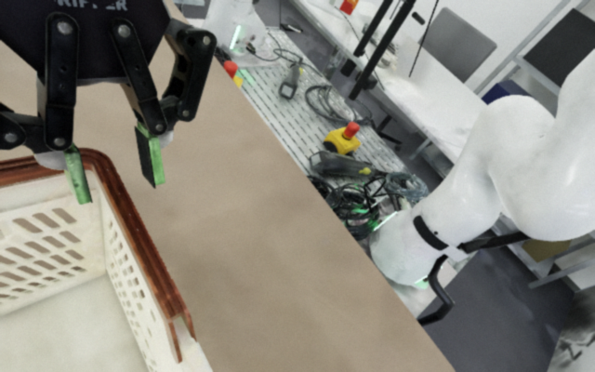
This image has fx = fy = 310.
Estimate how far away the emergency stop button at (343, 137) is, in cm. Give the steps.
Real span ~ 9.9 cm
Edge pixels: (328, 133), (360, 142)
Span in the image = sqrt((360 - 328)**2 + (142 - 133)**2) = 33 px
Depth = focal length * real span / span in the image = 310 * 9.9 / 33 = 93.0 cm
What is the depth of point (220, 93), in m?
0.660
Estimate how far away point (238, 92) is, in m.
0.687
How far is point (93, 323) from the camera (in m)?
0.331
